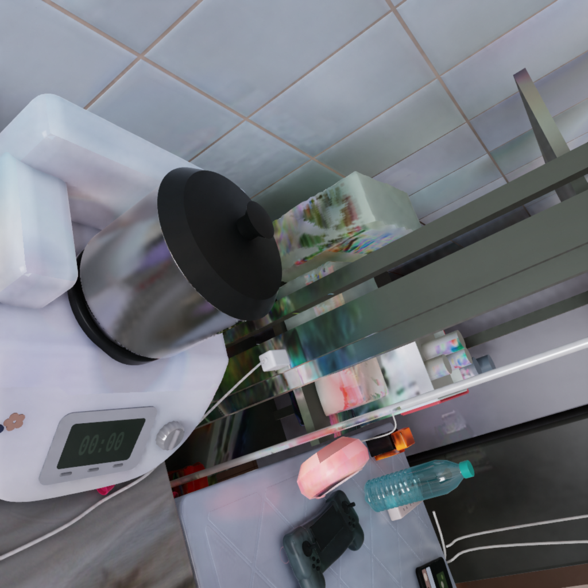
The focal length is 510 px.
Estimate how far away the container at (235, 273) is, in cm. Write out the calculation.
True size ≈ 15.3 cm
Opposite edges: (161, 181), (276, 295)
Size in the image = √((276 − 161)² + (295 − 181)²) = 162 px
Depth = focal length × true size ÷ size in the image = 510 × 15.3 ÷ 162 = 48.2 cm
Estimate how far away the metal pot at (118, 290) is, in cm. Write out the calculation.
True size ≈ 14.5 cm
Opposite edges: (108, 225), (187, 349)
Size in the image = √((187 − 108)² + (349 − 225)²) = 147 px
Depth = focal length × true size ÷ size in the image = 510 × 14.5 ÷ 147 = 50.3 cm
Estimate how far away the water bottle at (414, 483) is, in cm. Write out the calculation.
True size ≈ 23.6 cm
Opposite edges: (364, 497), (473, 468)
Size in the image = √((473 − 364)² + (497 − 468)²) = 113 px
Depth = focal length × true size ÷ size in the image = 510 × 23.6 ÷ 113 = 106.5 cm
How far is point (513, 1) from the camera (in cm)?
70.9
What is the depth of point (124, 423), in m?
0.572
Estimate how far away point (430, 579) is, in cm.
115.4
